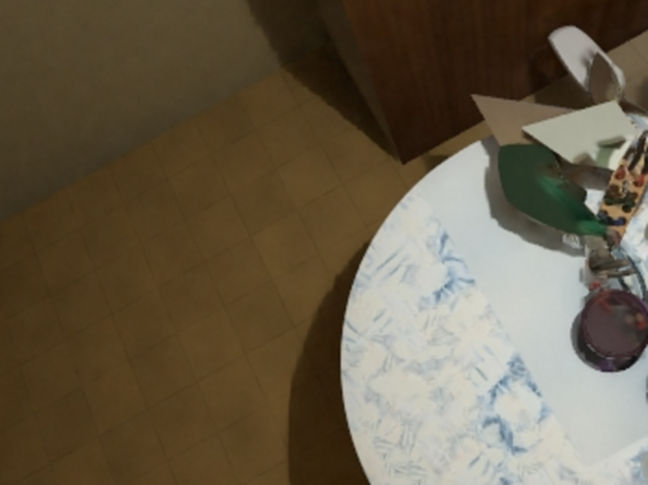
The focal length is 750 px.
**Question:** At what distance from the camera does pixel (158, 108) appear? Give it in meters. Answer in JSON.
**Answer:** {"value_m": 2.83}

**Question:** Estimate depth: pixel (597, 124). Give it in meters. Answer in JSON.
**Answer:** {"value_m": 1.61}

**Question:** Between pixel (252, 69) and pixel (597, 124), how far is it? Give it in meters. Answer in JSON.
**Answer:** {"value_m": 1.58}

